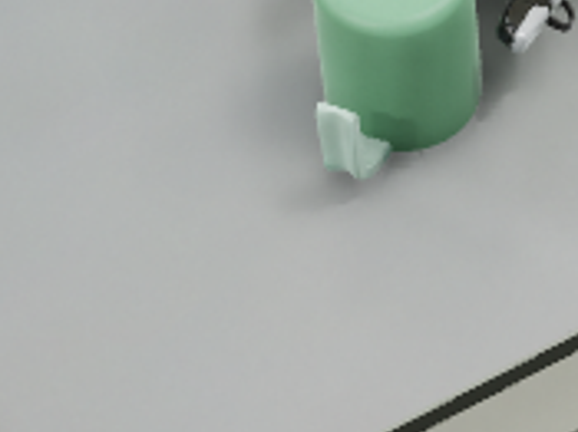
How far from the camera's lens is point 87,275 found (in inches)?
37.81

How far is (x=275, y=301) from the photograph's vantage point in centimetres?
94.0

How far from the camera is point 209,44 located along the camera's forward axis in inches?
40.66

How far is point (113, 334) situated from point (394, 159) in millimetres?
172

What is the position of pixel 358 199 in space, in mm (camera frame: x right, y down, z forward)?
(36, -9, 967)

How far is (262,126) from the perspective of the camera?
1.00 m

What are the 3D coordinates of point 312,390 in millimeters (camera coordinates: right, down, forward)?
(12, 85, 910)

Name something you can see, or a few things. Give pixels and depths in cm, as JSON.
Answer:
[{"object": "green cup", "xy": [427, 77], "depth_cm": 92.9}]

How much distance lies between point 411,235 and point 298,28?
152mm

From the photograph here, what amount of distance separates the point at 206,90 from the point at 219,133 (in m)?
0.03

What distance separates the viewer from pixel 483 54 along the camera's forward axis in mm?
1009

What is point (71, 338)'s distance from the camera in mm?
942

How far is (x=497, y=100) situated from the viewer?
99.1cm

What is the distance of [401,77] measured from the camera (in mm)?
925
